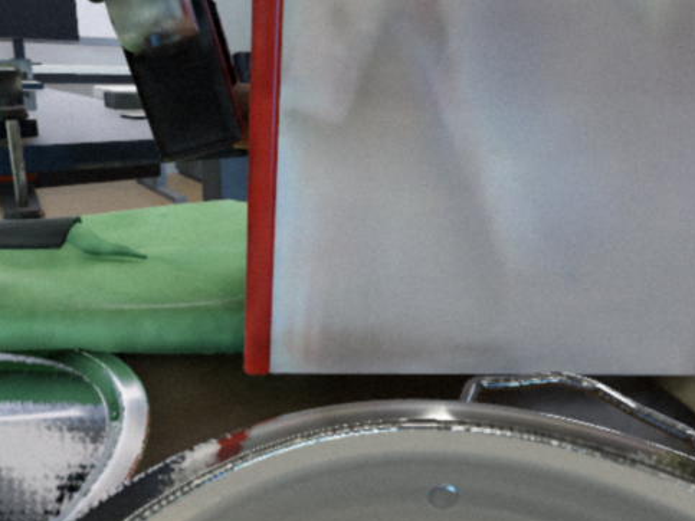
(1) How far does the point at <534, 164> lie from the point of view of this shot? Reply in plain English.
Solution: I'd say 10.2 cm.
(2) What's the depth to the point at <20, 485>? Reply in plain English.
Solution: 9.5 cm.
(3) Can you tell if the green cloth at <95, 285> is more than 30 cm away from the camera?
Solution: no
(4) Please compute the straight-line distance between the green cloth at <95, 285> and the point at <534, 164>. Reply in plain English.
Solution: Roughly 13.5 cm in a straight line.
